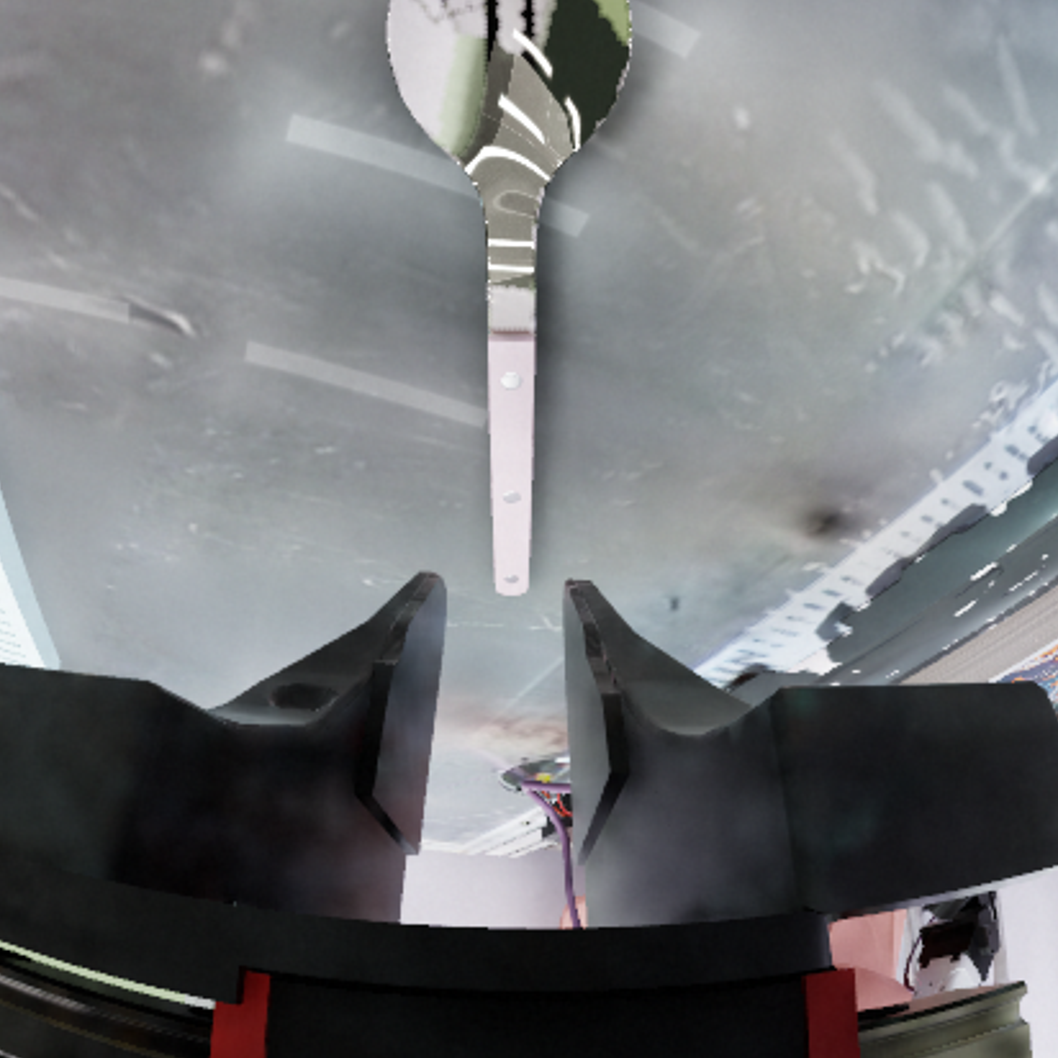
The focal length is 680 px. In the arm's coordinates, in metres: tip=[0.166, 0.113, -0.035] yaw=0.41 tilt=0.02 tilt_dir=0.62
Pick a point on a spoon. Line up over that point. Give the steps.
Spoon: at (502, 104)
Where the gripper would land: (503, 406)
Error right in the picture ~ -0.001 m
Error up in the picture ~ 0.077 m
Picture right, in the arm's axes = (cos(yaw), sin(yaw)) = (cos(0.41), sin(0.41)) = (0.917, 0.399)
Picture up, in the arm's axes = (-sin(yaw), cos(yaw)) = (-0.399, 0.917)
Move = error right * picture right + error up * picture up = -0.001 * (0.917, 0.399) + 0.077 * (-0.399, 0.917) = (-0.032, 0.070) m
New position = tip + move = (0.166, 0.113) + (-0.032, 0.070) = (0.134, 0.183) m
Distance to move = sqrt((-0.032)**2 + 0.070**2) = 0.077 m
Lined up before moving (within 0.02 m)? 0.077 >= 0.02, so no
